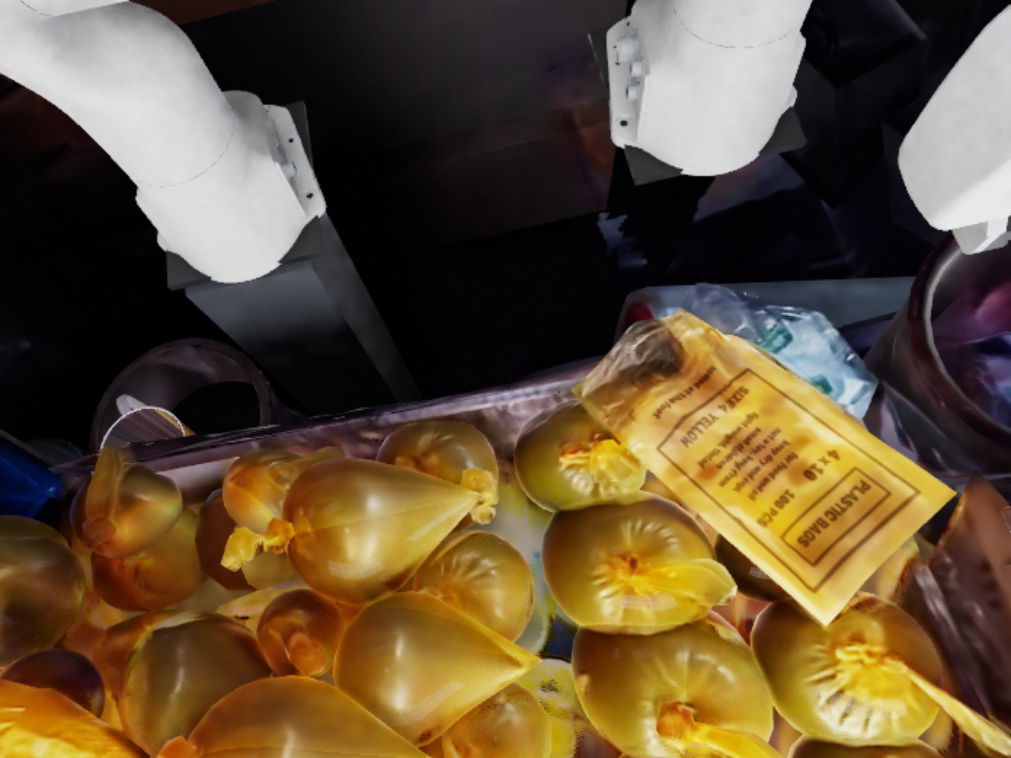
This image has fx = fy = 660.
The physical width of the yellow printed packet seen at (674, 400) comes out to 0.132 meters.
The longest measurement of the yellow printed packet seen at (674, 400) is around 0.261 meters.
